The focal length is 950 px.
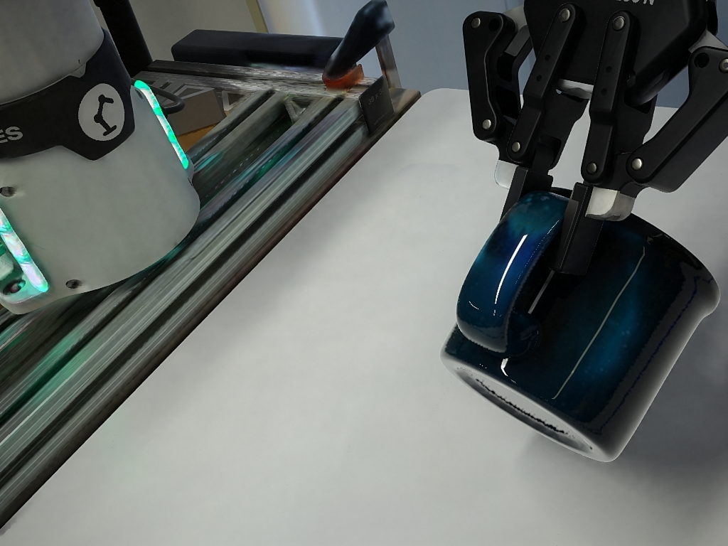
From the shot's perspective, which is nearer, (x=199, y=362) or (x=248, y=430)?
(x=248, y=430)

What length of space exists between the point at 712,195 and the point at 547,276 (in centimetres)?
28.3

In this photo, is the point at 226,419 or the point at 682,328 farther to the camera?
the point at 226,419

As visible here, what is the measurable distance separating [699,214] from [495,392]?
25.2 cm

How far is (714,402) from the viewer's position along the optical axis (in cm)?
50.9

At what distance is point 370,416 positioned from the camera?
0.562 meters

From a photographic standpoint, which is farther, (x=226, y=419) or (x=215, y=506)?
(x=226, y=419)

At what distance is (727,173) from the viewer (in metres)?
0.659

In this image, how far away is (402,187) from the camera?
0.744 meters

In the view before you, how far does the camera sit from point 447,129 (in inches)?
31.34

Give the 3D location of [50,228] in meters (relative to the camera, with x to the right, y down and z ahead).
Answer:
(-0.206, -0.029, 0.625)

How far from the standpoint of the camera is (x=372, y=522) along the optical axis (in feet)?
1.646

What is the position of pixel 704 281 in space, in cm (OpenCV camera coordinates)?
(14.9, 0.4, 41.8)

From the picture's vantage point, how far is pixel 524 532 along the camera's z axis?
47.5 centimetres

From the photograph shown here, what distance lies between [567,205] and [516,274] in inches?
1.44

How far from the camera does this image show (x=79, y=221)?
628 millimetres

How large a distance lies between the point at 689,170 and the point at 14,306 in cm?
45.8
